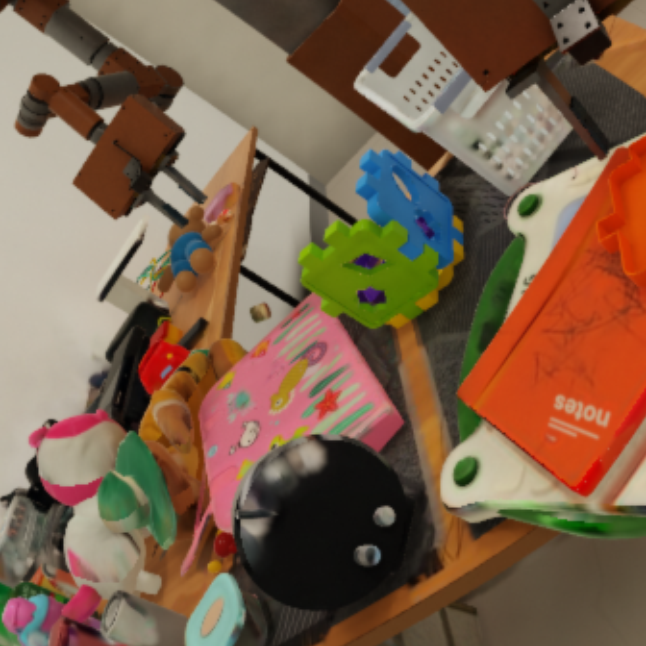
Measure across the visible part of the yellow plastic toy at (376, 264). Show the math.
True size ~ 15.8 cm
Endpoints: (345, 313), (432, 178)
Size in pixels = sqrt((432 - 345)**2 + (313 - 178)**2) = 161 px
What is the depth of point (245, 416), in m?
0.673
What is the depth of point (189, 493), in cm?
70.0
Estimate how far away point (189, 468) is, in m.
0.754
